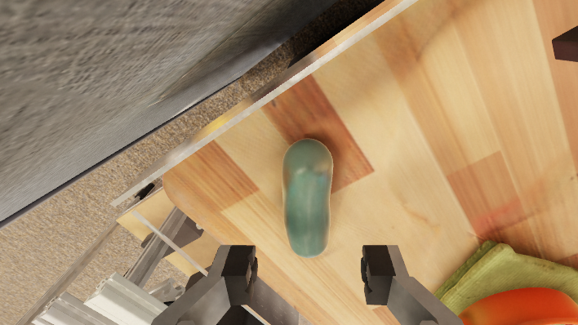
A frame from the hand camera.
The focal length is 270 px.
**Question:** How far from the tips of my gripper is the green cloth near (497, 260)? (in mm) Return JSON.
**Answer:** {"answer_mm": 121}

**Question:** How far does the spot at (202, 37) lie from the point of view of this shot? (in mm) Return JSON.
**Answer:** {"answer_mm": 105}

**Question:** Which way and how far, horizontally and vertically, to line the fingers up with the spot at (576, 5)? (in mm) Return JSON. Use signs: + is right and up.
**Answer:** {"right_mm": 108, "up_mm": 98}

